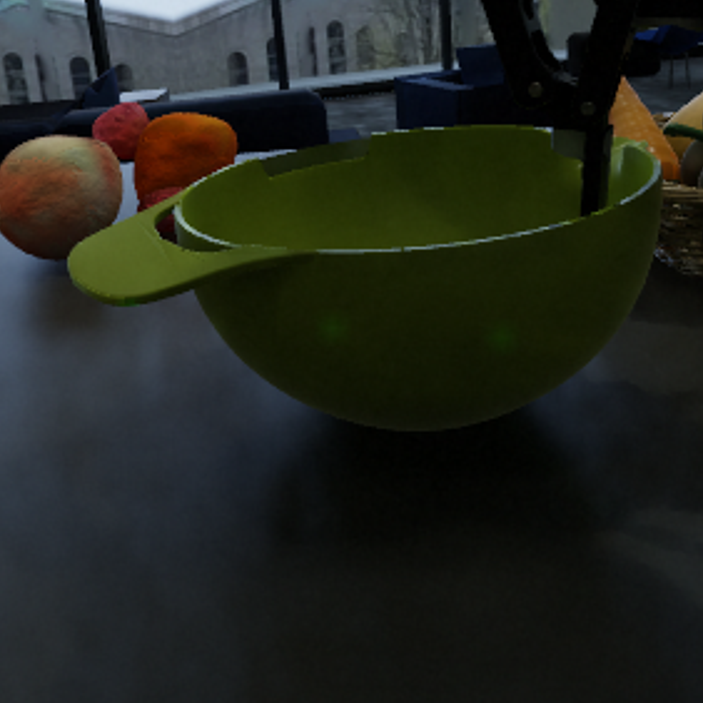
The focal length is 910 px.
Input: Please estimate how far the peach @ (36, 210) lies from the surface at (597, 153).
Output: around 36.9 cm
Input: Please compute the straight-line distance between the green bowl @ (447, 240) and the surface at (654, 422).
Output: around 13.6 cm
Input: The peach @ (36, 210) — depth?
Output: around 55.0 cm
Input: Tell me how far into the scene the surface at (602, 275) sits, measured from the camera.
Output: around 29.2 cm
Input: Check if the green bowl @ (447, 240) is closer to camera than the surface at (13, 168).
Output: yes
